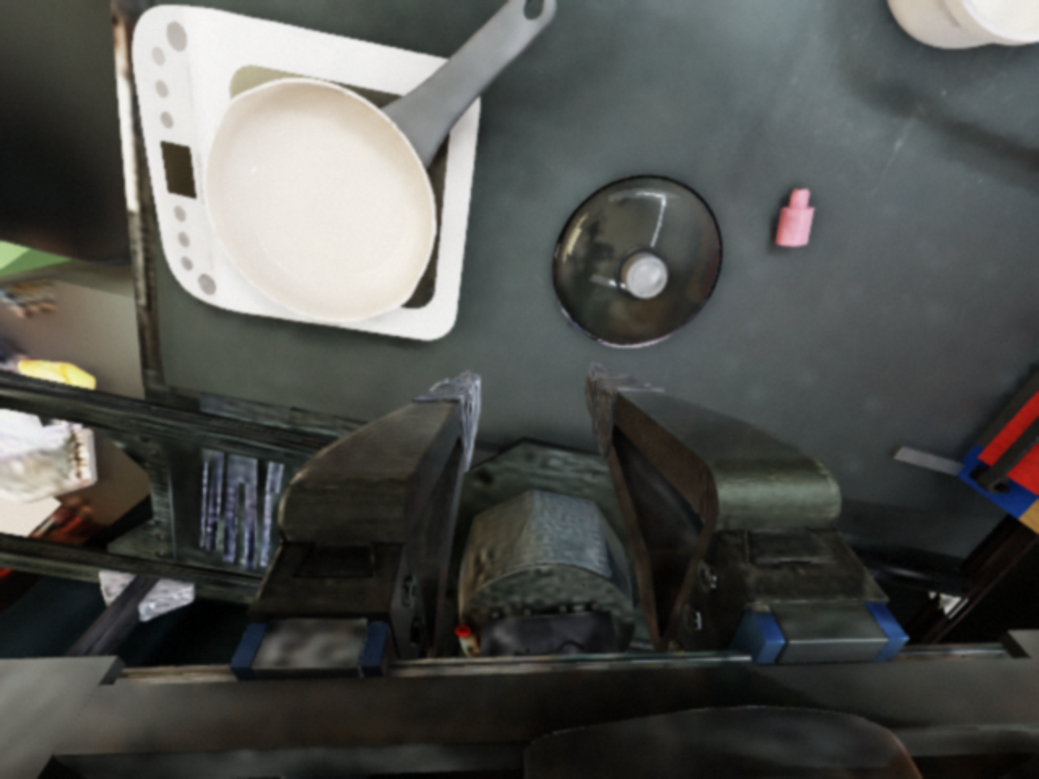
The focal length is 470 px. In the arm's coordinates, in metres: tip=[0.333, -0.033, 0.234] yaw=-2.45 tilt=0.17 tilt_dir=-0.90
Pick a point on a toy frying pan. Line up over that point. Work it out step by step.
Toy frying pan: at (323, 250)
Where the gripper would land: (519, 262)
Error right in the picture: about -0.116 m
Error up in the picture: about 0.015 m
Picture right, in the arm's axes = (cos(yaw), sin(yaw)) = (cos(-2.45), sin(-2.45)) = (-0.770, -0.638)
Picture up, in the arm's axes = (-sin(yaw), cos(yaw)) = (0.638, -0.770)
Move = error right * picture right + error up * picture up = -0.116 * (-0.770, -0.638) + 0.015 * (0.638, -0.770) = (0.099, 0.062) m
Target = tip + move = (0.333, -0.033) + (0.099, 0.062) = (0.432, 0.029) m
Length of the move = sqrt(0.099^2 + 0.062^2) = 0.117 m
Lined up to begin with (within 0.02 m)? 0.117 >= 0.02, so no
